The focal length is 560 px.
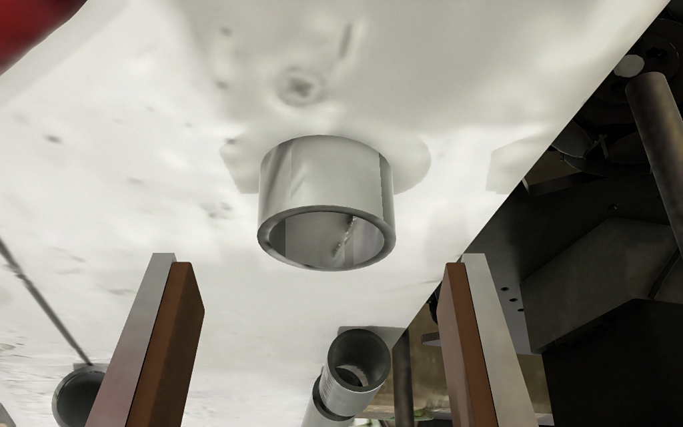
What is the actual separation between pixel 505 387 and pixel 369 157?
0.046 meters

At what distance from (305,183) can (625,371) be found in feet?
1.272

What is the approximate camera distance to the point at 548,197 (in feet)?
1.312

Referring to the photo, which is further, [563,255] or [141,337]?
[563,255]

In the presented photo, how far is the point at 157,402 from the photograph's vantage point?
0.079 metres

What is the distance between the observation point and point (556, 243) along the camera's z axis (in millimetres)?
459

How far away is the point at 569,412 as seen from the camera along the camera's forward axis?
0.451 metres

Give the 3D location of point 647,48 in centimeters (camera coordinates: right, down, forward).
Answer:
(19.8, -10.7, 36.2)

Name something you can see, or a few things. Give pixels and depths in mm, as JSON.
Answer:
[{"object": "grey pipe ring", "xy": [353, 219], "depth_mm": 118}]

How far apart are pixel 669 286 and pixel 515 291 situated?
0.160 m

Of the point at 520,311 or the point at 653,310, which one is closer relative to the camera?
the point at 653,310

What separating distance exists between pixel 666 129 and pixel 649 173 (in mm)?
81

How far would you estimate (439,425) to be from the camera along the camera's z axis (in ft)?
2.960

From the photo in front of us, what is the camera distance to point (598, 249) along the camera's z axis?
0.430 m

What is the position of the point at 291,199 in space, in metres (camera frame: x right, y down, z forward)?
(-0.008, -0.002, 0.094)

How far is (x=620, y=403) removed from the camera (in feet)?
1.310

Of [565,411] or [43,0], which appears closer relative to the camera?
[43,0]

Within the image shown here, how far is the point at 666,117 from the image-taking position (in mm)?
278
